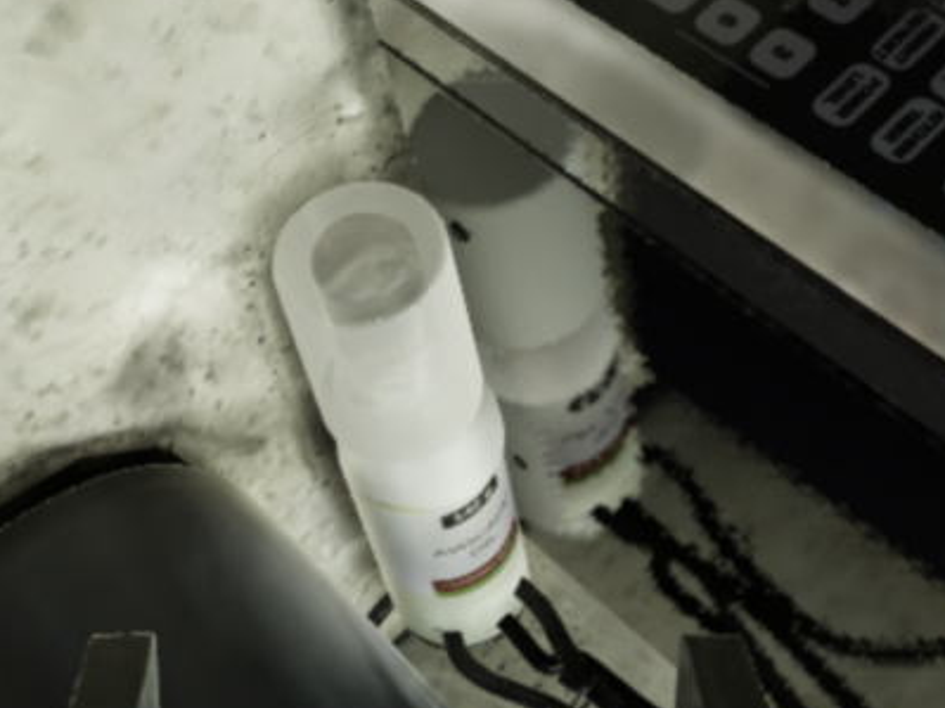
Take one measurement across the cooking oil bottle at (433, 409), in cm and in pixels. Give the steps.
True size ≈ 5.3 cm
Edge pixels: (336, 442), (491, 390)
Size in the image = √((491 - 336)² + (442 - 390)²) = 163 px
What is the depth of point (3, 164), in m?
0.384
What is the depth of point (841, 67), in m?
0.339
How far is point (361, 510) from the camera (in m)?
0.550
